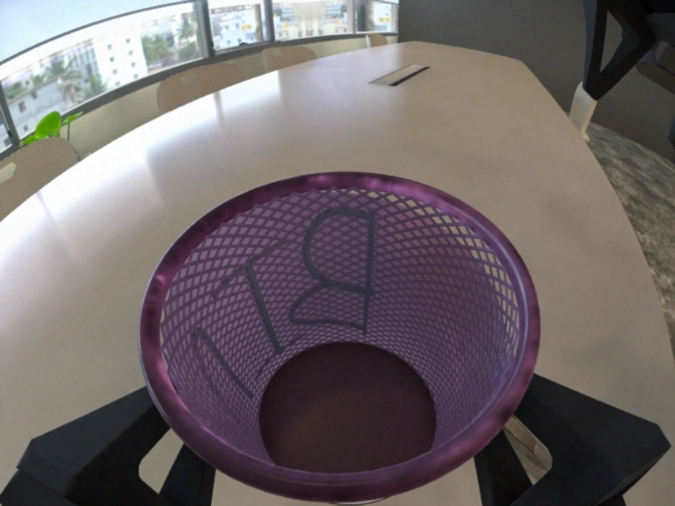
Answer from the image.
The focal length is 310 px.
How much distance separates the camera from the purple mesh bin at (360, 380), in inches? No need to be exact. Reply in plain English. 5 in or so.
What is the distance between the camera and the surface at (297, 417), in inches? No need to be exact. Reply in plain English. Depth: 5 in.
What depth would a depth sensor at the camera report for the surface at (286, 393), in inches? No need to be exact. Reply in plain English. It's roughly 5 in from the lens.
Guess how far the surface at (401, 416) is from the lens. (Unit: inches) No need to be exact. Reply in plain English. 5 in from the camera.
Which of the surface at (214, 307) or the surface at (235, 67) is the shorter distance from the camera? Reply in plain English. The surface at (214, 307), I think.
